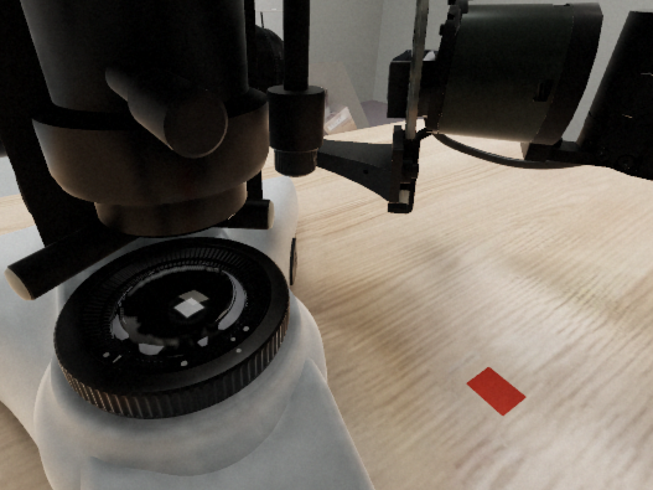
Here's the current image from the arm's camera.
Prompt: How far back from the lens is pixel (x=302, y=142)? Roughly is fine.
Response: 15 cm

Prompt: How far back from the lens is pixel (x=416, y=83)? Roughly is fine.
Response: 18 cm

Prompt: How far back from the lens is pixel (x=275, y=278)? Roughly is fine.
Response: 11 cm

